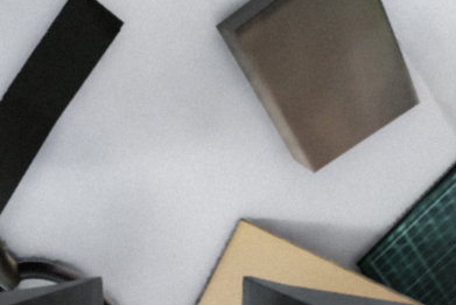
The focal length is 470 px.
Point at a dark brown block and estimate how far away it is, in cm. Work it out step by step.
Location: (336, 23)
Opposite edges: (256, 96), (388, 19)
Apparent size = √((388 − 256)² + (96 − 19)²) = 153 px
Real size ≈ 7.2 cm
Distance = focal length × real size / apparent size = 470 × 7.2 / 153 = 22.1 cm
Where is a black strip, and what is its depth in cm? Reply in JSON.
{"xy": [9, 122], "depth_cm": 19.9}
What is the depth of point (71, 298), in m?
0.12
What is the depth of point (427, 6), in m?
0.25
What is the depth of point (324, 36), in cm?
21.6
